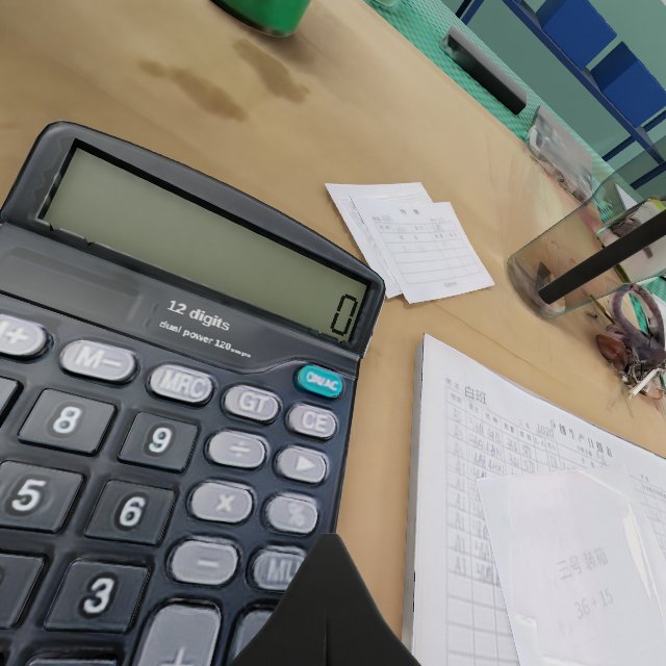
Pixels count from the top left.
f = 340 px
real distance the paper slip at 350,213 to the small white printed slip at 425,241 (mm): 62
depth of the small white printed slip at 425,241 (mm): 238
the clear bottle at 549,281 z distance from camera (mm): 255
